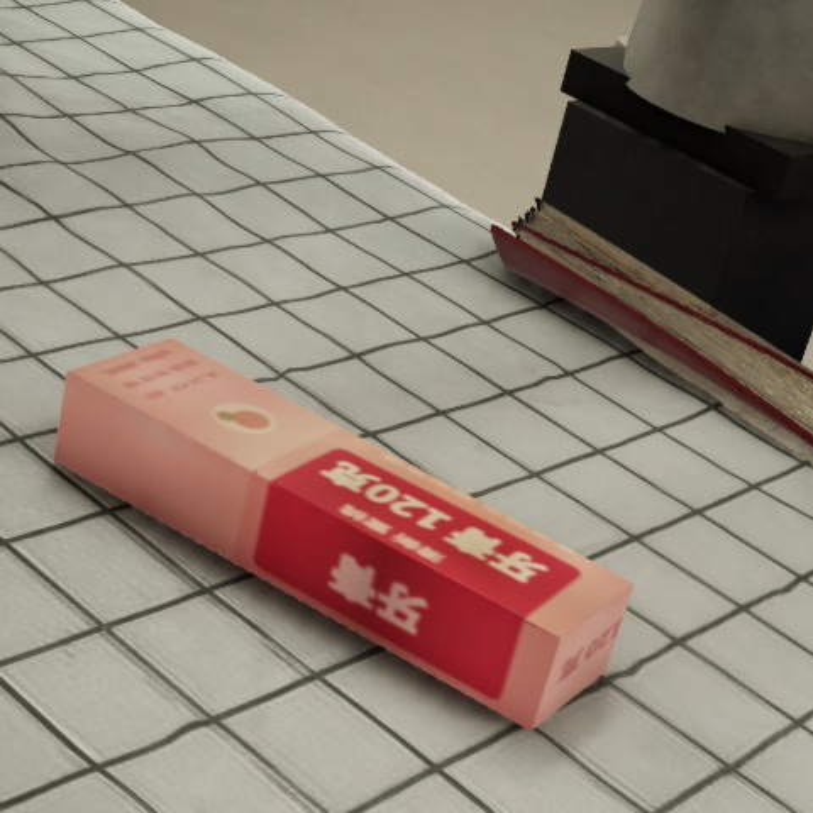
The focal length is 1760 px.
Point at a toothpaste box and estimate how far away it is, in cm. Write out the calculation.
Pixel: (327, 530)
Opposite edges: (64, 381), (606, 669)
Span in the image = √((606 − 64)² + (669 − 381)²) = 614 px
Actual span ≈ 19.2 cm
Depth = focal length × actual span ÷ span in the image = 1760 × 19.2 ÷ 614 = 55.0 cm
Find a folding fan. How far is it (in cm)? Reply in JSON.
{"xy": [598, 266], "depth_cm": 76.7}
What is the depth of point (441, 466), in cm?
62.9
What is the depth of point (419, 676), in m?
0.515
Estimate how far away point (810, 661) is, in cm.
57.7
